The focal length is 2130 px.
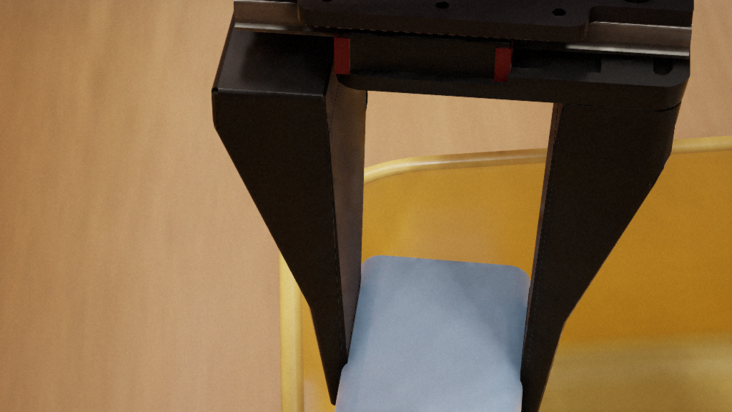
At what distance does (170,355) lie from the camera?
589 mm

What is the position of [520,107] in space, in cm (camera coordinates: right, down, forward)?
(4.9, -3.1, 67.8)

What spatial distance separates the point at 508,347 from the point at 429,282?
2.4cm

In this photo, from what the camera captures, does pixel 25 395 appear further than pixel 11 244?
No

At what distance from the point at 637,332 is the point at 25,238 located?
18.8 centimetres

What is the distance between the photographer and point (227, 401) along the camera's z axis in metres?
0.573

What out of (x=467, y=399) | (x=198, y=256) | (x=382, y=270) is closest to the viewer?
(x=467, y=399)

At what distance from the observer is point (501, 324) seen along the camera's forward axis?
425 millimetres

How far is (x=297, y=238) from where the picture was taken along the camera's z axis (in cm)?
39.8

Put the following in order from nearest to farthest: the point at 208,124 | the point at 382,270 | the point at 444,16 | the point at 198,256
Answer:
the point at 444,16
the point at 382,270
the point at 198,256
the point at 208,124

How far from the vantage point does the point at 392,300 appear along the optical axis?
16.95 inches

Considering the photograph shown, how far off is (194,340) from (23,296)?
0.056 meters

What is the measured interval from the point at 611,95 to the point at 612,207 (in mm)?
25

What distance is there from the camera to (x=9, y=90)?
702 mm

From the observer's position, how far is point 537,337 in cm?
40.8

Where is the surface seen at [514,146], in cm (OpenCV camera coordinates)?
(4.6, -1.8, 66.1)

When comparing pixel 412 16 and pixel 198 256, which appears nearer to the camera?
pixel 412 16

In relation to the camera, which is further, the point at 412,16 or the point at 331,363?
the point at 331,363

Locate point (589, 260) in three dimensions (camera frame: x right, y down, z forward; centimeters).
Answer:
(4.1, 1.0, 39.4)

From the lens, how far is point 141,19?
733 mm

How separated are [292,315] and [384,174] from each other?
6.0cm

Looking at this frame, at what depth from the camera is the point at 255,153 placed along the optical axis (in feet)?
1.267

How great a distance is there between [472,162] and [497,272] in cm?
11.0
